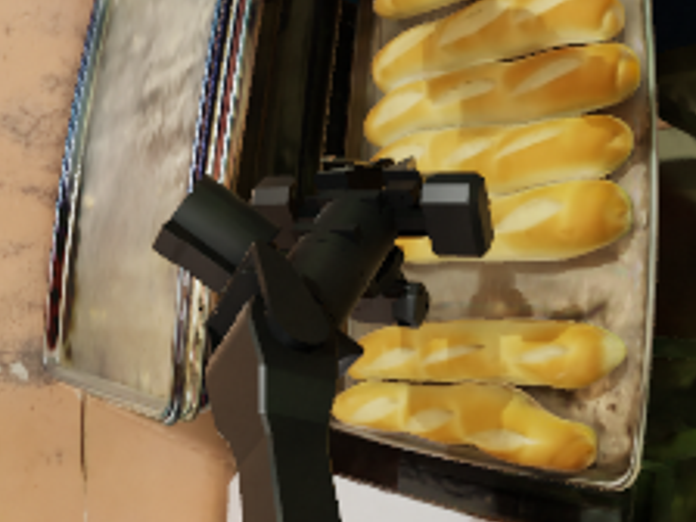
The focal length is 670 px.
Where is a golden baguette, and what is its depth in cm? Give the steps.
Position in the image: (433, 352)
Endpoints: (487, 320), (487, 381)
Size in pixels = 381 − 320 = 61 px
Real size ≈ 6.3 cm
Distance = focal length × real size / size in pixels = 670 × 6.3 / 61 = 69.2 cm
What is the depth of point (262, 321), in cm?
34.2
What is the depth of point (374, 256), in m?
0.449
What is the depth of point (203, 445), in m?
1.123
